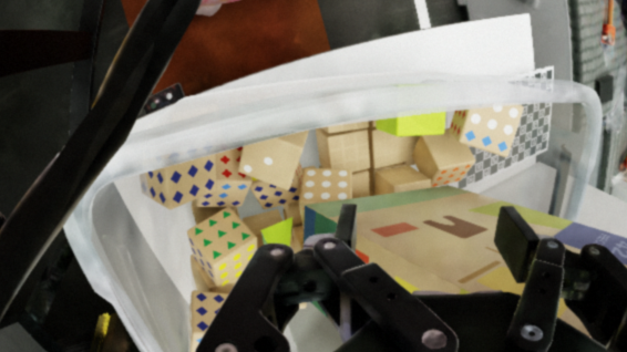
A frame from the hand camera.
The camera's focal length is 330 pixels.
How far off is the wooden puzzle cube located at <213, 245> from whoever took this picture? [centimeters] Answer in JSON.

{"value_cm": 31.2}

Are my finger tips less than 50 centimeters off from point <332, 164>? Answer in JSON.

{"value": true}

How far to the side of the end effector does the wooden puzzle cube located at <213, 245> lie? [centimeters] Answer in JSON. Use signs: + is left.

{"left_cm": 18.3}

